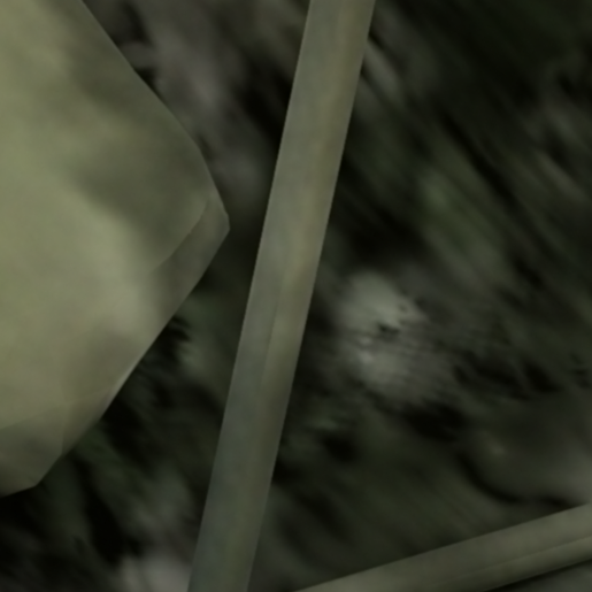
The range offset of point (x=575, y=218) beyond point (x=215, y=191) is 10.2 cm.
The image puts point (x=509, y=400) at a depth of 64.2 cm.
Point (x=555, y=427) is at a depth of 63.9 cm.
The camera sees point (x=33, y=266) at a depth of 54.5 cm.
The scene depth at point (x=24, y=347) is 54.3 cm.
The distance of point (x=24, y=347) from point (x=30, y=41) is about 3.9 cm.
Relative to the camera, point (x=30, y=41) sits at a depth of 56.7 cm.
